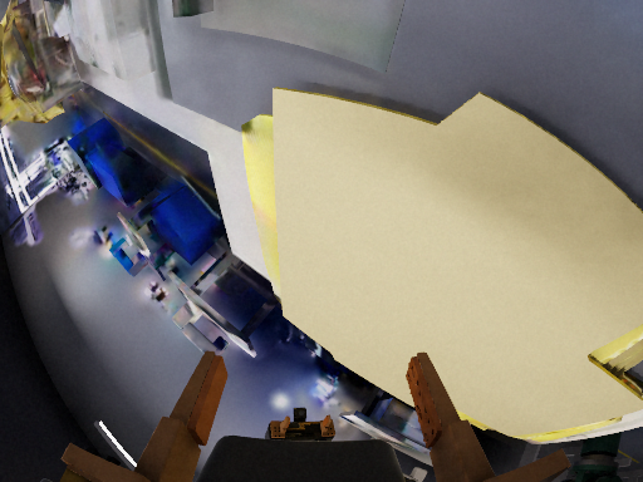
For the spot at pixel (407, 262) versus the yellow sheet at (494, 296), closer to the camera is the yellow sheet at (494, 296).
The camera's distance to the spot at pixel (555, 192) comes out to 12 cm.
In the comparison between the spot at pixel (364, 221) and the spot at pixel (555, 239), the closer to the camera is the spot at pixel (555, 239).
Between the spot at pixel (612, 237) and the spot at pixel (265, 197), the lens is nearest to the spot at pixel (612, 237).
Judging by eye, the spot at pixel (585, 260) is 13 cm from the camera.
